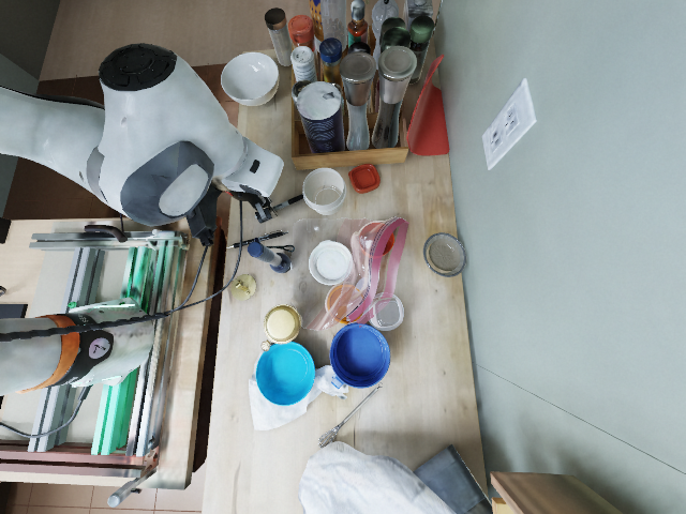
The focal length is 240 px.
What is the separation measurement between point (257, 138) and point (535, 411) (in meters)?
0.766

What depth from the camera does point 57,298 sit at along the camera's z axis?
0.616 m

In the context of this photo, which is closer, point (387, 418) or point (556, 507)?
point (556, 507)

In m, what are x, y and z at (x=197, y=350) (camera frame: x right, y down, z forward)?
(-0.345, 0.223, 0.573)

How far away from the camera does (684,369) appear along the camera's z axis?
175 mm

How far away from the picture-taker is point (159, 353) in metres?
0.532

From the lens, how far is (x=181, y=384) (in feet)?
1.836

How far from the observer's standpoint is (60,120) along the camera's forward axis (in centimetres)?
25.2

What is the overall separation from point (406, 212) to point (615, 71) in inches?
14.27

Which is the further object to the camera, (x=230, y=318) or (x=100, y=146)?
(x=230, y=318)

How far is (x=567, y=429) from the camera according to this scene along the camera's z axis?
27.9 centimetres

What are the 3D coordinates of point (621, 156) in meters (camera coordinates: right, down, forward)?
(0.242, -0.087, 0.210)

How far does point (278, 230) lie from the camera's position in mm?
559

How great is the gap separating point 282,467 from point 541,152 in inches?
26.39

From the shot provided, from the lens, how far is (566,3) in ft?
0.839

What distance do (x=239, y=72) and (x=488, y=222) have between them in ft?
2.334

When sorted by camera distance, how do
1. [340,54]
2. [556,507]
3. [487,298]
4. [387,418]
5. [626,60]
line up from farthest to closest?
[340,54] → [387,418] → [487,298] → [556,507] → [626,60]

